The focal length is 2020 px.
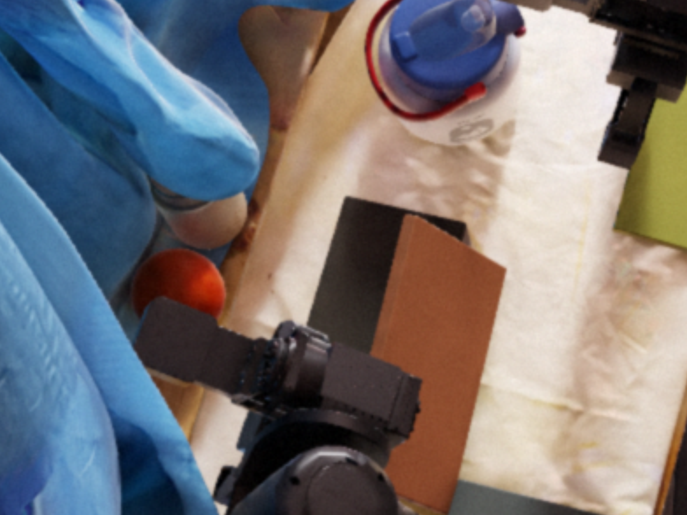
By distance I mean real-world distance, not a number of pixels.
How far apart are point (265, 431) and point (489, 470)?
1.181 ft

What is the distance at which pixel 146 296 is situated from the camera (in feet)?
4.998

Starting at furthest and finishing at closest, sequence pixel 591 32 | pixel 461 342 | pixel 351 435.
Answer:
1. pixel 591 32
2. pixel 461 342
3. pixel 351 435

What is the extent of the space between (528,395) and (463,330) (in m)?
0.077

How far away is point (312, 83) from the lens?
1.643 m

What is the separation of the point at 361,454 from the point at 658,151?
0.516 m

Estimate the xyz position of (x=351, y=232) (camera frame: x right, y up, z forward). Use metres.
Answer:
(0.006, 0.020, 1.590)

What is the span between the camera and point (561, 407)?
1.580 meters

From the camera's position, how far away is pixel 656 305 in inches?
62.86

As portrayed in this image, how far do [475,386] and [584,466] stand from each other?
0.104 metres

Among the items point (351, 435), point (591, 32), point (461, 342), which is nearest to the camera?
point (351, 435)

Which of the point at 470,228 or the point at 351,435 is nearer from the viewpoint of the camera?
the point at 351,435

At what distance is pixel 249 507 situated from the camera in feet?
3.984

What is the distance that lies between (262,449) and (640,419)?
16.01 inches

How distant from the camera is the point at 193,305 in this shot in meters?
1.521

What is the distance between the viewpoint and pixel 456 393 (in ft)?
5.119

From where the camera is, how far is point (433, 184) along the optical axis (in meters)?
1.650

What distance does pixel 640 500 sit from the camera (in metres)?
1.538

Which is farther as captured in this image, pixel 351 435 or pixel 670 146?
pixel 670 146

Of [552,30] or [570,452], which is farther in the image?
[552,30]

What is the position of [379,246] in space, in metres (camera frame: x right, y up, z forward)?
(0.028, 0.009, 1.583)

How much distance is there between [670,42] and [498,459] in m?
0.361

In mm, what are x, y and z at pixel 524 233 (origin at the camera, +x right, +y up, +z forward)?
(146, 19, 1626)
